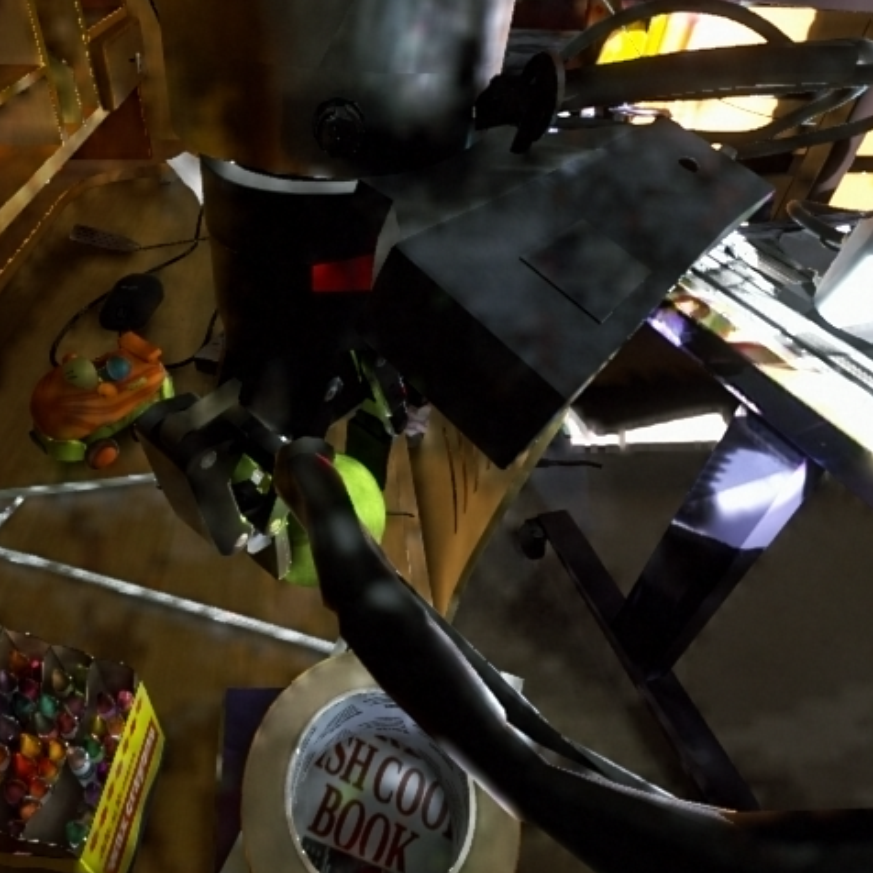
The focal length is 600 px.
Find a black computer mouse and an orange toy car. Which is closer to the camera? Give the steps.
Black computer mouse: pixel (129, 294), depth ~ 68.8 cm
Orange toy car: pixel (61, 400), depth ~ 49.9 cm
Depths: 49.9 < 68.8
Closer to the camera: orange toy car
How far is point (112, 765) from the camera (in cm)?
27.2
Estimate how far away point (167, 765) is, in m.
0.34
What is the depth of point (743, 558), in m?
0.79
